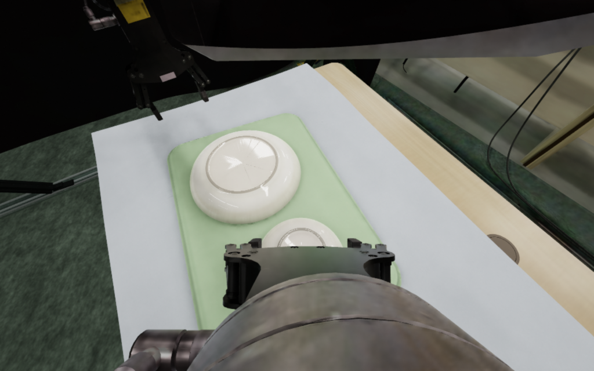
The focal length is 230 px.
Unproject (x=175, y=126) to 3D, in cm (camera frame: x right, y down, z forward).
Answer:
(-24.4, -11.8, 45.8)

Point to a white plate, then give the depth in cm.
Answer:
[238,185], 33.1 cm

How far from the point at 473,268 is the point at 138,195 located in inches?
20.26

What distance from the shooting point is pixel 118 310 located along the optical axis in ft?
0.941

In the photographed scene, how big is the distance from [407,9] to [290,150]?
361 mm

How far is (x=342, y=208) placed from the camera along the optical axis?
13.47 inches

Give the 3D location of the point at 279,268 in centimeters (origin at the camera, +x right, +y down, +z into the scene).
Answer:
(-0.7, 3.4, 9.5)

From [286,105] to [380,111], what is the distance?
0.686 feet

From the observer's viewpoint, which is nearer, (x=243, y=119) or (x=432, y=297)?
(x=432, y=297)

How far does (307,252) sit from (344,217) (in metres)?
0.222

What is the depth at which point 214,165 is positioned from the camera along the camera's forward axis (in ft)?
1.149

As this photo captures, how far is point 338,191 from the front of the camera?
35.9 cm

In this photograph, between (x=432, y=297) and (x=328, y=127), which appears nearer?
(x=432, y=297)

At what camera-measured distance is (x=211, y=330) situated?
0.213 feet

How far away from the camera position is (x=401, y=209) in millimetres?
359

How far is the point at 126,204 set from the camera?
365mm

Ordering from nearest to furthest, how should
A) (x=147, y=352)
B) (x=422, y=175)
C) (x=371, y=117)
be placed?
1. (x=147, y=352)
2. (x=422, y=175)
3. (x=371, y=117)

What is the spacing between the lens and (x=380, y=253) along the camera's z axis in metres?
0.124
